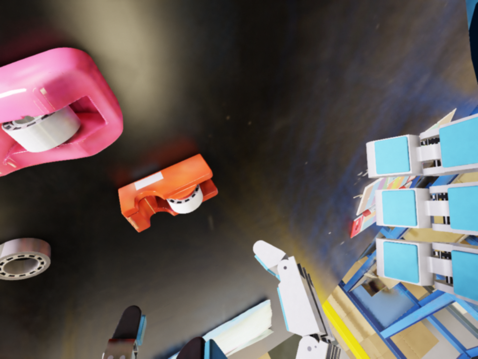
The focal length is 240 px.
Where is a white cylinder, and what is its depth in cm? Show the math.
Location: (50, 127)
Opposite edges: (39, 118), (48, 149)
Span in the image = √((48 - 39)² + (149 - 118)²) = 32 px
Physical span ≈ 1.8 cm
Distance = focal length × physical span / span in the image = 240 × 1.8 / 32 = 13.5 cm
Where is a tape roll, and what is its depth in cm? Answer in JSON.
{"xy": [8, 252], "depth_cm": 21.1}
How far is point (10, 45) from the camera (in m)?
0.141
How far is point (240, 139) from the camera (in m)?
0.277
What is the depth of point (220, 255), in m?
0.440
